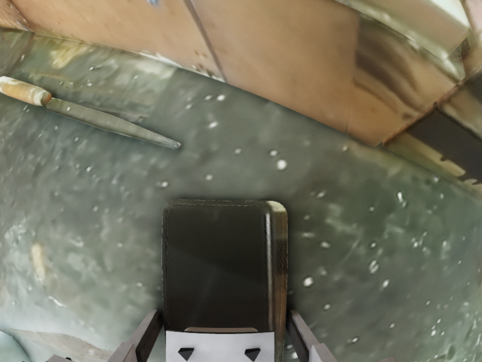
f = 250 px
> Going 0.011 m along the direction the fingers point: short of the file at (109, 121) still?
Yes
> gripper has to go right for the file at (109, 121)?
No
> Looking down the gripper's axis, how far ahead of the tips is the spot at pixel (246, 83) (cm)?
2.9 cm
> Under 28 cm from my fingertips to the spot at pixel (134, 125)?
Yes
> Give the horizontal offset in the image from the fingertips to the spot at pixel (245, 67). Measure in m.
0.015 m to the right
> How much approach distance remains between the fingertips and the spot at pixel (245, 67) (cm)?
1.0 cm
